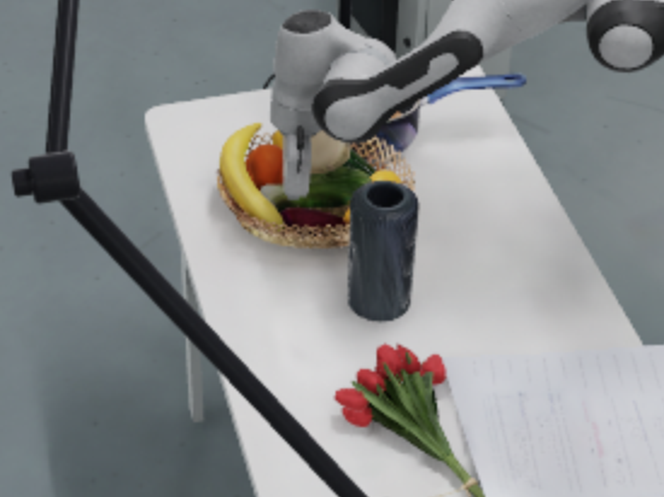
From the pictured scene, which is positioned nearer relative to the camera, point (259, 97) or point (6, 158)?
point (259, 97)

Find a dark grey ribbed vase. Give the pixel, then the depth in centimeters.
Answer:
(385, 240), 222.0 centimeters

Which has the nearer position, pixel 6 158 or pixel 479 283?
pixel 479 283

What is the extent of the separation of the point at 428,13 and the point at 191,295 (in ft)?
3.512

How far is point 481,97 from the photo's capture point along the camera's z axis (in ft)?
8.989

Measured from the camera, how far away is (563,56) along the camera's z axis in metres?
4.113

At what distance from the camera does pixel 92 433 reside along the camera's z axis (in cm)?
314.1

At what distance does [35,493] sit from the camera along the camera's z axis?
302.5 centimetres

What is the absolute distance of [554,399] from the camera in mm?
2231

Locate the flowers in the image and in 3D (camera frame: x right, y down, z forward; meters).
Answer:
(418, 418), at (0.115, 0.227, 2.135)

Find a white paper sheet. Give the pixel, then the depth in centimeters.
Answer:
[546,435], 218.2 centimeters

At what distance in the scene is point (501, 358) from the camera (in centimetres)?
228.3

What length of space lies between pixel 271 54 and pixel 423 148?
5.034ft

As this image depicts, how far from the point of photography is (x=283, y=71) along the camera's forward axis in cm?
228.8

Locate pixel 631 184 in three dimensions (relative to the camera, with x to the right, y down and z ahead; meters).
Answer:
(0.692, -0.149, 3.743)

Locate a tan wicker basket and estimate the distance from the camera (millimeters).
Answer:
(274,235), 2432 millimeters

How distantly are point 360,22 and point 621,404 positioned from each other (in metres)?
1.844

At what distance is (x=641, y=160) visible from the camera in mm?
3809

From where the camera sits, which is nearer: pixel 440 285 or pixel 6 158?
pixel 440 285

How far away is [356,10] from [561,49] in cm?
59.1

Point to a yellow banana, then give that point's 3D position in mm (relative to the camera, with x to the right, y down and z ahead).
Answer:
(245,186), at (-134, -95, 2441)

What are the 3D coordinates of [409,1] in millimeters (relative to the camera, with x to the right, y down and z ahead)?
(177, -571, 3670)
